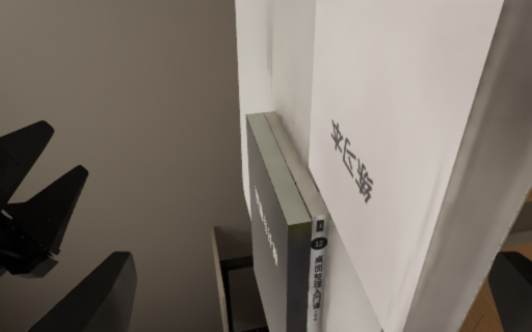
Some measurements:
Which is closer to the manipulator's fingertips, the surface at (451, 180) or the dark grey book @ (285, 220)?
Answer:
The surface at (451, 180)
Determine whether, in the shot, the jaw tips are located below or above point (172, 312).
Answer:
Above
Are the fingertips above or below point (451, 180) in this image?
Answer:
Below
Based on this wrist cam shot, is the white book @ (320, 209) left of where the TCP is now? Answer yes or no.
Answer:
No
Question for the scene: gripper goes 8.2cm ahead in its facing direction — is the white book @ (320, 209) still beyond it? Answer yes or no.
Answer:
Yes
